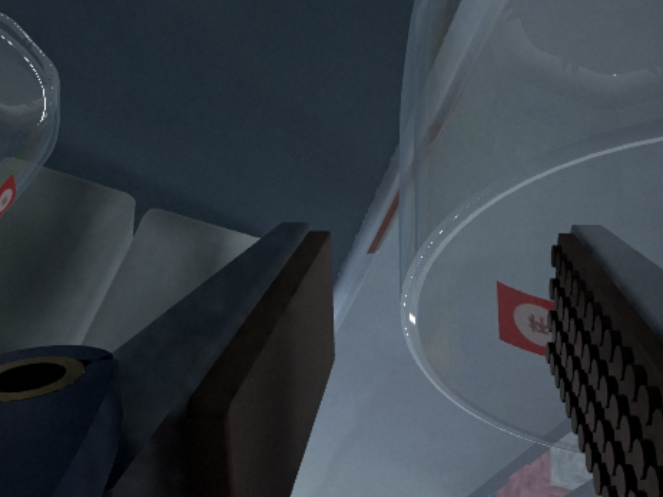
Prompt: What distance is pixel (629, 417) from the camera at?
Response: 5.8 centimetres

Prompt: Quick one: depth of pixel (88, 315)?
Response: 36.7 centimetres

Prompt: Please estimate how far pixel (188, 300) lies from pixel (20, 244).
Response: 32.0 centimetres

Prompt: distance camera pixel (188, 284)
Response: 37.3 centimetres

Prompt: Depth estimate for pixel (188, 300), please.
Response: 7.1 centimetres

